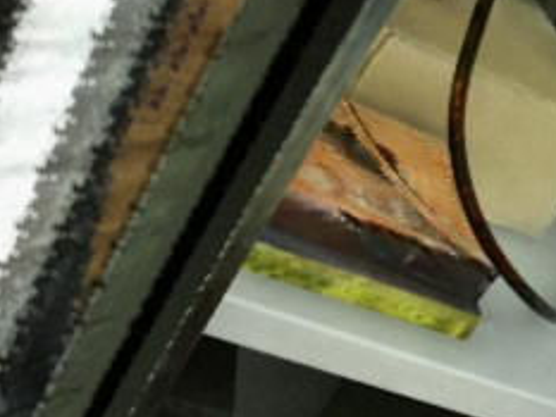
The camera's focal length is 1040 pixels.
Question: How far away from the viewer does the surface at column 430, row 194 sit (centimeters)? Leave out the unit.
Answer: 39.2

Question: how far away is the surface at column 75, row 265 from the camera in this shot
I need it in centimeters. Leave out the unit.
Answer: 24.1

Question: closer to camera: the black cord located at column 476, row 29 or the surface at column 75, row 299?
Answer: surface at column 75, row 299

